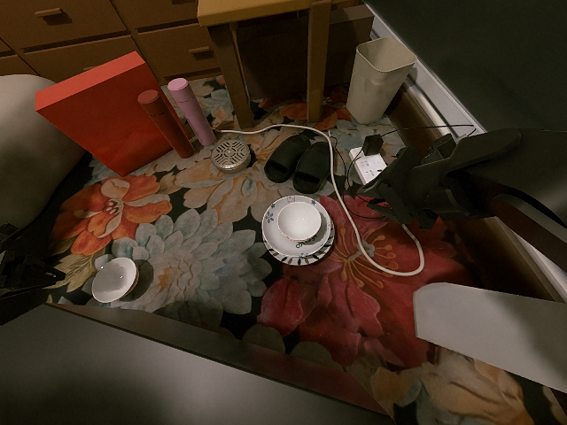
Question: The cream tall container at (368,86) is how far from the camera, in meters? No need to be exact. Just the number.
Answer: 0.66

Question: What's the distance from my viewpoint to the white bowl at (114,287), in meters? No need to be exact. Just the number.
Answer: 0.55

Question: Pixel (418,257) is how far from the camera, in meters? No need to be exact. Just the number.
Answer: 0.53

